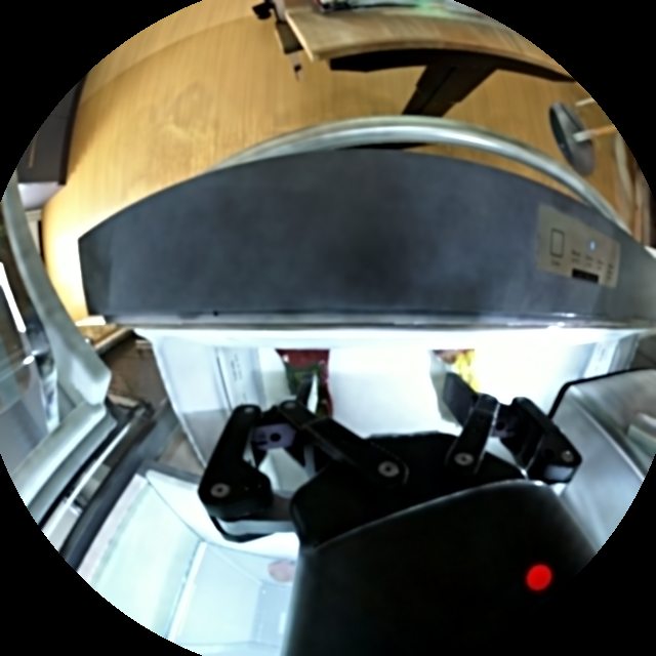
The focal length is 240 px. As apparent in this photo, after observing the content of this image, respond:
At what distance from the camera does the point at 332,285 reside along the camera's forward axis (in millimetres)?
134

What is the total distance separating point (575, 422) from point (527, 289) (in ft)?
0.463

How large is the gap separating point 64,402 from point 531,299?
15.59 inches

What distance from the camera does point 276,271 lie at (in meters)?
0.132

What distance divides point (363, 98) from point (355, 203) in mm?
1042

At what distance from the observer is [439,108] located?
1.189ft

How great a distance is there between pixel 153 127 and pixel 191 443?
1.422 meters

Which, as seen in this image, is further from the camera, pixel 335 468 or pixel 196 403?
pixel 196 403

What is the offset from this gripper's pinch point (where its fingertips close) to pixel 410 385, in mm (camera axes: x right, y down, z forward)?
(85, 49, 171)

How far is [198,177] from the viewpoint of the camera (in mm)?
112

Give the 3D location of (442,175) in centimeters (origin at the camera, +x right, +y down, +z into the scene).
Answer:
(6.5, -8.6, 10.8)

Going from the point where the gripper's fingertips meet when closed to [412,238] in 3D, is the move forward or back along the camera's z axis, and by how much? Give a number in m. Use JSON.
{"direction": "back", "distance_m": 0.042}

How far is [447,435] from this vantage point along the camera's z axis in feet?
0.276

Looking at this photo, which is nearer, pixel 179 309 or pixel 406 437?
pixel 406 437

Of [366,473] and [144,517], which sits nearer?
[366,473]

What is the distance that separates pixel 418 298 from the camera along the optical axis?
13.4 cm

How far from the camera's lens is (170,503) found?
0.201 meters

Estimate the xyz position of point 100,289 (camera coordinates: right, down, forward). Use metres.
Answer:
(-0.194, -0.033, 0.140)

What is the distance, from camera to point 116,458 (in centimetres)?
29.5

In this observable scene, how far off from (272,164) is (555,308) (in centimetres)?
22.2

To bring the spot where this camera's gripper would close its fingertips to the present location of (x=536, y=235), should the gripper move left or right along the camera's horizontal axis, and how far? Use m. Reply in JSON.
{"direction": "right", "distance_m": 0.106}

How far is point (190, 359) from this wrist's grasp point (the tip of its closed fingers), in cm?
21.2

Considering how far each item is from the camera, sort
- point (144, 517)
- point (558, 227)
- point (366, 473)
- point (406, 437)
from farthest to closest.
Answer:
point (144, 517)
point (558, 227)
point (406, 437)
point (366, 473)

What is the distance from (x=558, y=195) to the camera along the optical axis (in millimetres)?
99

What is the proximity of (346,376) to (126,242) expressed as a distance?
0.301 metres

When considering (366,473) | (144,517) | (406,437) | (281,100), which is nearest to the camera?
(366,473)

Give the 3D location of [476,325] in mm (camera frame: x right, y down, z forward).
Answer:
(112, -2, 159)
